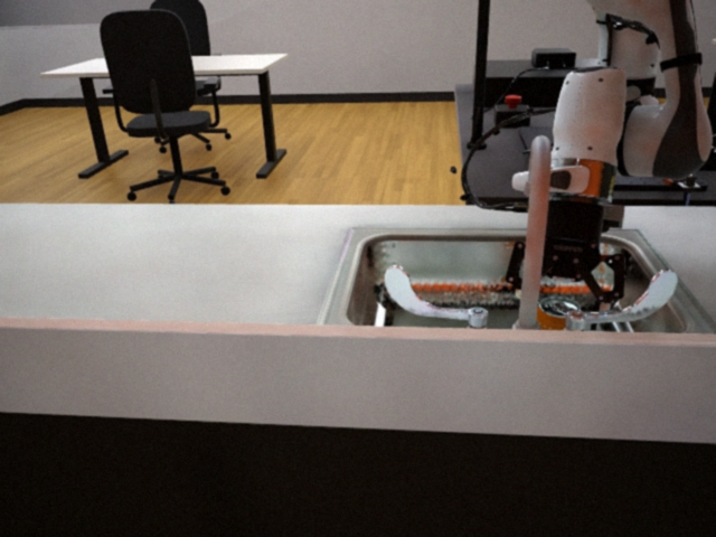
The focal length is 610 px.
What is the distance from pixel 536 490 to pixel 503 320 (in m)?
0.398

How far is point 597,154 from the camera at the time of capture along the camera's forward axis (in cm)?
77.4

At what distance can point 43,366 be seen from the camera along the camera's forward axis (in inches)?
23.85

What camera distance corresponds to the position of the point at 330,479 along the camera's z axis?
62.9 centimetres

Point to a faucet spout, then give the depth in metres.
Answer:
(537, 163), 0.577 metres

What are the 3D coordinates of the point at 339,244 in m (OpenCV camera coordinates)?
(-0.030, -0.039, 0.992)

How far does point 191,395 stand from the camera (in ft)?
1.972

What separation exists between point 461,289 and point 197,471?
549 millimetres

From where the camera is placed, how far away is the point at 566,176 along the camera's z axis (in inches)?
30.27

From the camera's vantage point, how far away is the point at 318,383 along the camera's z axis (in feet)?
1.894

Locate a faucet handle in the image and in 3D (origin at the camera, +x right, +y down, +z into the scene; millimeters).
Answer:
(477,316), at (126, 50, 645)

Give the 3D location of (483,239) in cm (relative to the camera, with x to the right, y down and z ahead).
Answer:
(20.7, -4.7, 100.3)

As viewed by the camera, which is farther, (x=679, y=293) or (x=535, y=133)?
(x=535, y=133)

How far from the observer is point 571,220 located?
2.576 feet

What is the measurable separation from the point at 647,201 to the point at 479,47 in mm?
508

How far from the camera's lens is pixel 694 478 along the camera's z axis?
1.893 ft

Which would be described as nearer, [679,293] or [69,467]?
[69,467]

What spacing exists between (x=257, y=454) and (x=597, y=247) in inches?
19.71

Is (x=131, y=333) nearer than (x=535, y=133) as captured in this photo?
Yes
